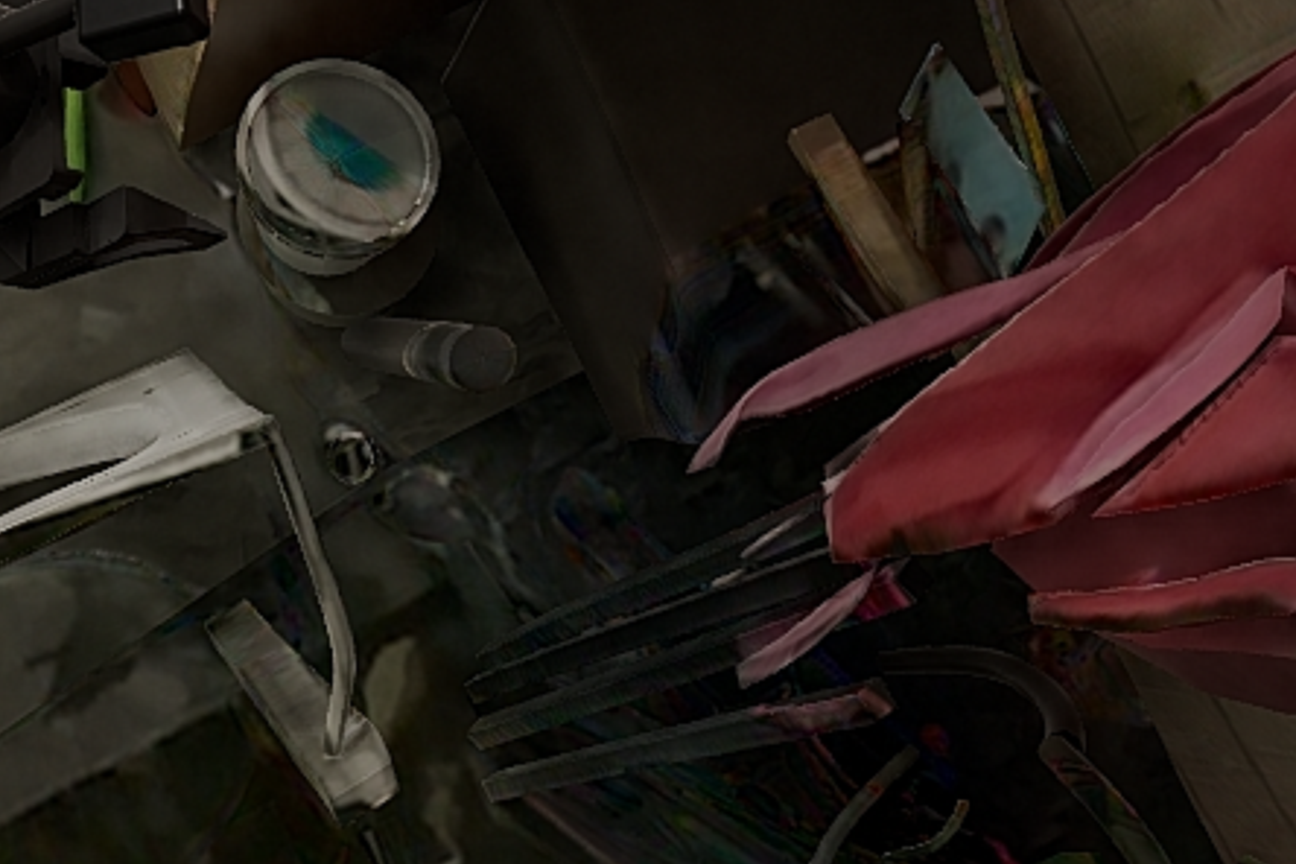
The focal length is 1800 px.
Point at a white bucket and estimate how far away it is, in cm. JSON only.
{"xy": [337, 150], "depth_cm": 122.1}
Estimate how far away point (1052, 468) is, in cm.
78.7
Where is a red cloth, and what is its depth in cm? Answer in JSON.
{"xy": [1247, 299], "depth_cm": 73.9}
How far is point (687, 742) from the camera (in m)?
1.233
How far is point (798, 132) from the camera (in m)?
1.194
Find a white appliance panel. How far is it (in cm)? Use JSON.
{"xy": [325, 737], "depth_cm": 114.9}
